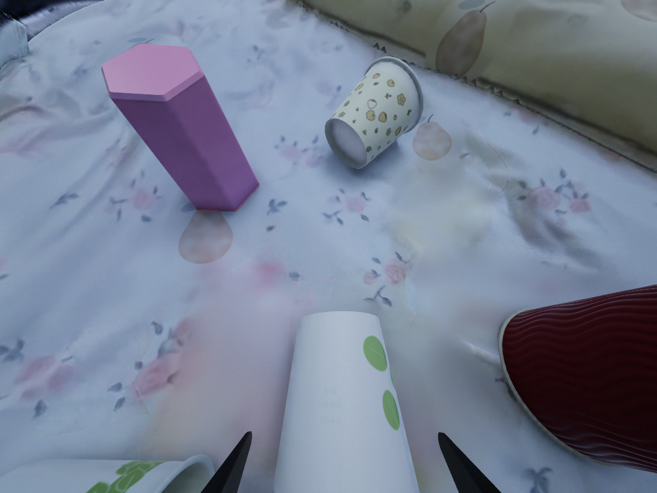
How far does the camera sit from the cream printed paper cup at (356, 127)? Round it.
I'd say 0.17 meters.
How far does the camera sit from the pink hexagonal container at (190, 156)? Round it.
I'd say 0.14 meters.
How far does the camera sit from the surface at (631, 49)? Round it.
I'd say 0.18 meters.
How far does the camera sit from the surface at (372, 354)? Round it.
I'd say 0.10 meters.
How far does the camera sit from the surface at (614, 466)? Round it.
I'd say 0.12 meters.
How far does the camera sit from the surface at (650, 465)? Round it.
I'd say 0.09 meters.
